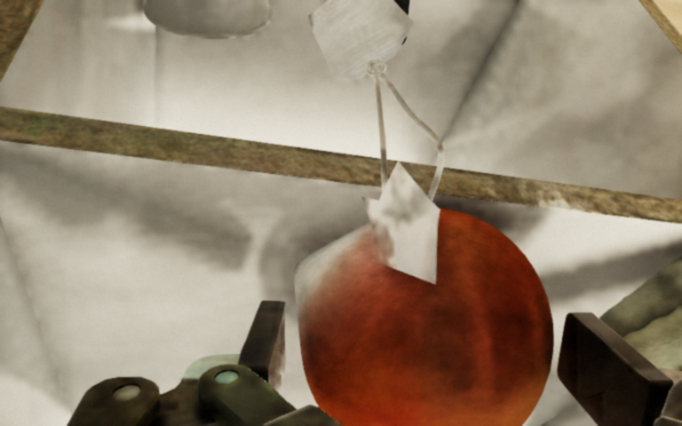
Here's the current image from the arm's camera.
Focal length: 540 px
How far left/right must the TCP travel to sit in line with pixel (41,44)?
(A) left 4.8 inches
(B) right 4.8 inches
-> (A) left 4.8 inches
Work out where to send the fingers, relative to themselves, to reach pixel (67,106).
(A) left 5.2 inches; up 2.4 inches; forward 2.7 inches
(B) left 5.2 inches; down 2.4 inches; forward 2.7 inches
(C) right 5.2 inches; up 2.4 inches; forward 2.7 inches
(D) right 5.2 inches; down 2.4 inches; forward 2.7 inches
-> (A) left 5.2 inches; up 2.4 inches; forward 2.7 inches
Along the approach direction, how far must the gripper still advance to reach pixel (41,44)?
(A) 0.7 inches
(B) 1.4 inches
-> (B) 1.4 inches
How far is pixel (408,53) in front of your fingers, counting only the direction they point?
(A) 25.8 inches
(B) 3.8 inches
(C) 7.1 inches
(D) 13.6 inches
-> (D) 13.6 inches
